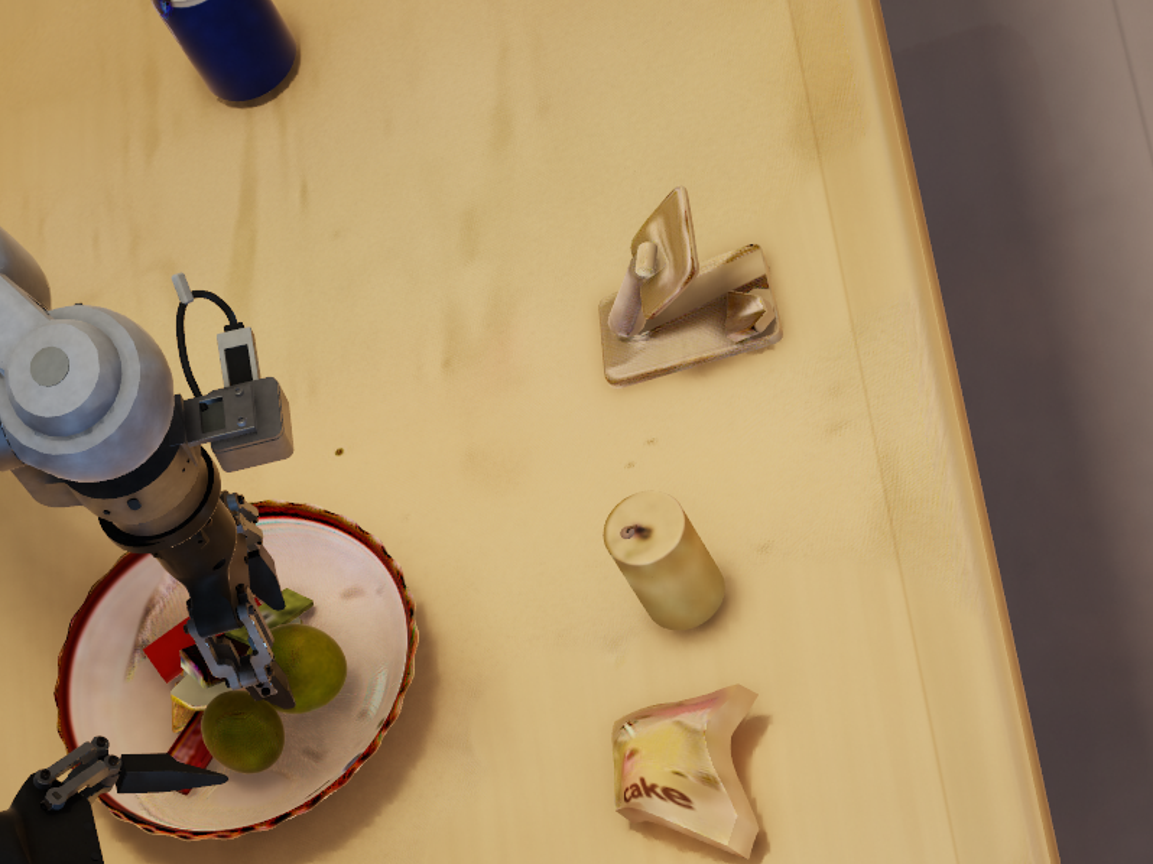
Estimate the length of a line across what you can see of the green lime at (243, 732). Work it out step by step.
Real size ~ 5.2 cm
Edges: (203, 713), (281, 751)
Size in pixels = sqrt((281 - 203)**2 + (751 - 713)**2) = 87 px
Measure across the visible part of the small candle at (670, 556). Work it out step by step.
Real size ~ 4.9 cm
Edges: (628, 582), (700, 538)
Size in pixels = sqrt((700 - 628)**2 + (582 - 538)**2) = 84 px
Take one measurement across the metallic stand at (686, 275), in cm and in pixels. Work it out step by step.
Real size ~ 10.7 cm
Edges: (599, 301), (764, 253)
Size in pixels = sqrt((764 - 599)**2 + (301 - 253)**2) = 172 px
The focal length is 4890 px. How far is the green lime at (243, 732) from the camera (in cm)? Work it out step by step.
Distance = focal length * real size / size in pixels = 4890 * 5.2 / 87 = 292.3 cm
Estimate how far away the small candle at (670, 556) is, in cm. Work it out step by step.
Distance = focal length * real size / size in pixels = 4890 * 4.9 / 84 = 285.2 cm
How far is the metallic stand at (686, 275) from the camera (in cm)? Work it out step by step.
Distance = focal length * real size / size in pixels = 4890 * 10.7 / 172 = 304.2 cm
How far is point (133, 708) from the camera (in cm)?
296.1
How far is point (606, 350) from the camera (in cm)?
301.0
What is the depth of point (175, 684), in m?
2.956
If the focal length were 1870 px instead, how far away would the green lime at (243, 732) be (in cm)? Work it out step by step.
Distance = focal length * real size / size in pixels = 1870 * 5.2 / 87 = 111.8 cm
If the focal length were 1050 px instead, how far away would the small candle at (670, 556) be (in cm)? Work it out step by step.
Distance = focal length * real size / size in pixels = 1050 * 4.9 / 84 = 61.2 cm
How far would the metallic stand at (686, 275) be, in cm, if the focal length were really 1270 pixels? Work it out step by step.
Distance = focal length * real size / size in pixels = 1270 * 10.7 / 172 = 79.0 cm
